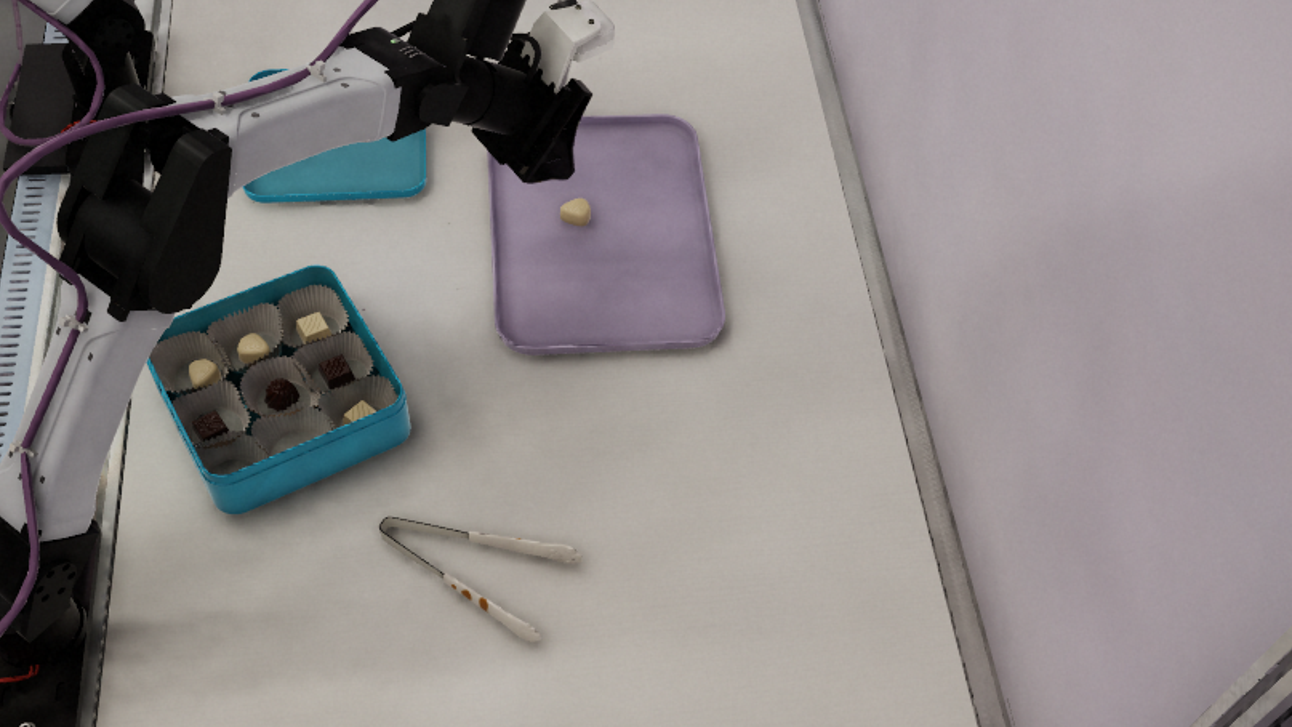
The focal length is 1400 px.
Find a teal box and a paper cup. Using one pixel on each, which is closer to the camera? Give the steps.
Teal box: at (229, 494), depth: about 117.4 cm
Paper cup: at (269, 332), depth: about 130.4 cm
Comparison: 117.4 < 130.4
Closer: teal box
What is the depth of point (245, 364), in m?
1.285
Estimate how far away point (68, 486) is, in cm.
99.8
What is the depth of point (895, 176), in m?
1.393
